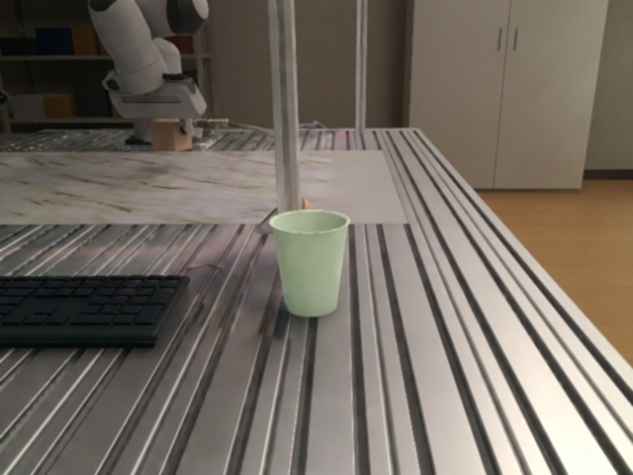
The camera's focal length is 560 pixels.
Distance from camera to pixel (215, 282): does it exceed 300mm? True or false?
True.
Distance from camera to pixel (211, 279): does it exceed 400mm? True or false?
True.
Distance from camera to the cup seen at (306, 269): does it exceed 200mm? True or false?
True.
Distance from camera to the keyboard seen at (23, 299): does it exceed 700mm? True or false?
False.
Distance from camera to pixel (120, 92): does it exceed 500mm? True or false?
True.
